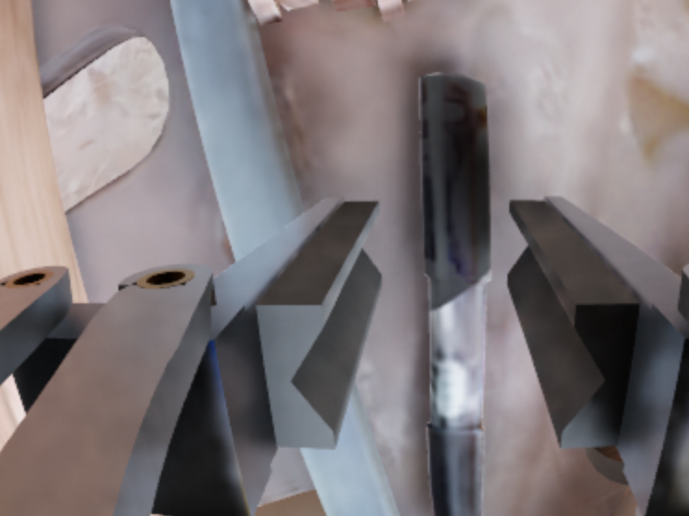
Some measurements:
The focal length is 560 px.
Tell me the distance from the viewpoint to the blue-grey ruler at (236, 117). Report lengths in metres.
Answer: ~0.136 m.
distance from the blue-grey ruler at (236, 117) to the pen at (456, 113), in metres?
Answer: ~0.055 m.
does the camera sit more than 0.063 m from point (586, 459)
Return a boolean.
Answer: True
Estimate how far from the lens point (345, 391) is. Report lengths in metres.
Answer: ~0.075 m.
